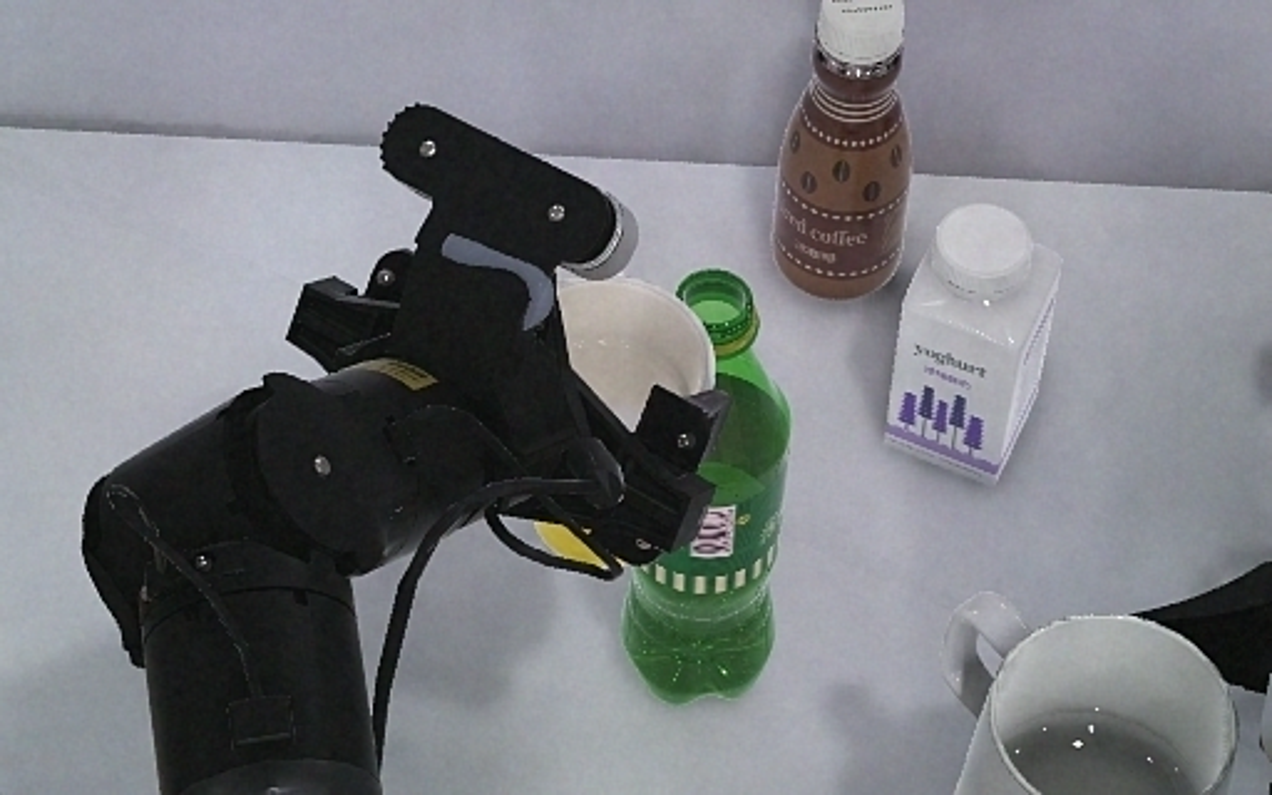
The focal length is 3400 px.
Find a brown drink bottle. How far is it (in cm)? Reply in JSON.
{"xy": [865, 150], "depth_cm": 141.5}
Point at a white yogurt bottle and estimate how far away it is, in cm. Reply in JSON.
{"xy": [945, 324], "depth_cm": 136.3}
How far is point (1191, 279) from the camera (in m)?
1.50
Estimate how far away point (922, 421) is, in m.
1.42
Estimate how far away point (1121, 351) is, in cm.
147.9
